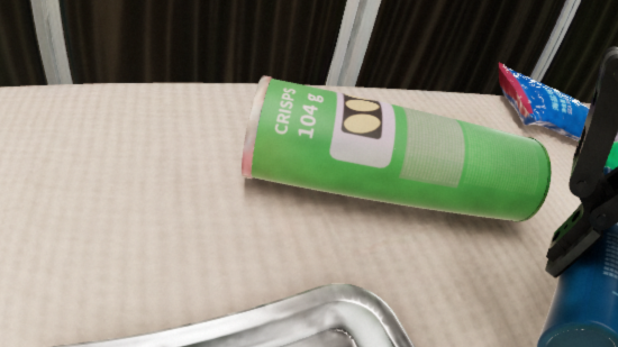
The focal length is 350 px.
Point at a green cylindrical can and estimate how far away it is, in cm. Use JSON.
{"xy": [298, 127], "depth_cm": 19.5}
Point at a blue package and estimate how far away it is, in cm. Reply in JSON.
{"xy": [546, 104], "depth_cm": 34.8}
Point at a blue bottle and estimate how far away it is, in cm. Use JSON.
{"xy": [588, 290], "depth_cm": 9.8}
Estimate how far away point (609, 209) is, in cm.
10.0
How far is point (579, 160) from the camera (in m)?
0.107
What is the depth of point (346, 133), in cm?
19.7
